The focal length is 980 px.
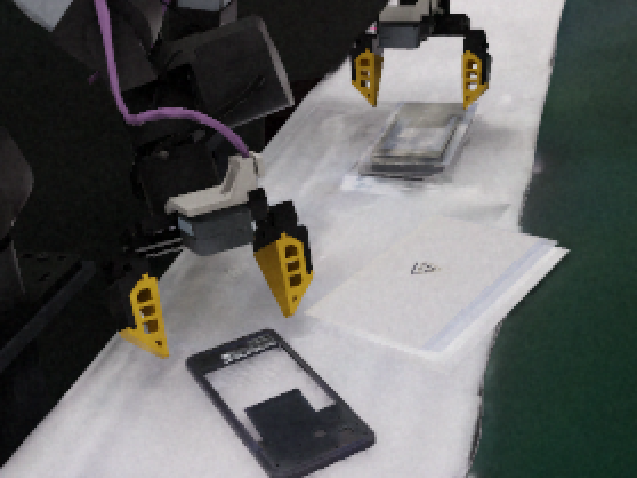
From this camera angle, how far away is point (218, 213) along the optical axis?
65.3 centimetres

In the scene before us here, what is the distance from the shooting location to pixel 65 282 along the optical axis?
864mm

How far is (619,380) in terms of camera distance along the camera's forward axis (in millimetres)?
685

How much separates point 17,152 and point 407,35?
15.81 inches

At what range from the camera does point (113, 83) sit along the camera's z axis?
64.6cm

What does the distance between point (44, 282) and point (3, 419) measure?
12.0cm

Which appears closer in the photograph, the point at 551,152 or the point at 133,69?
the point at 133,69

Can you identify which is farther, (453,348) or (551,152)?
(551,152)

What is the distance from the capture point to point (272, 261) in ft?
2.452

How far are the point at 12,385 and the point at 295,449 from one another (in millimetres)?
303

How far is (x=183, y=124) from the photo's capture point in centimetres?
72.0

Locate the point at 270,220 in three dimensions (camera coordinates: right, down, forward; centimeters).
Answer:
(-3.6, -1.4, 73.4)

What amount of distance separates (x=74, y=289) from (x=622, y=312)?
1.523ft

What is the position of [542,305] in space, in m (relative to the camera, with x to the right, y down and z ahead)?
(0.178, 0.052, 0.780)

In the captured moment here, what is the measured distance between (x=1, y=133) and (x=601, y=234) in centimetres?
52.0

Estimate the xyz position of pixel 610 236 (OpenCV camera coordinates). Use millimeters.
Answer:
(259, -2, 868)

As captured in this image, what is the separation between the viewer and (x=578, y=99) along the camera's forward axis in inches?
46.43

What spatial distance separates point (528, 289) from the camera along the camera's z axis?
794mm

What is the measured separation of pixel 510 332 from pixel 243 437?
22.7cm

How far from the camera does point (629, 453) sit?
61.9 centimetres
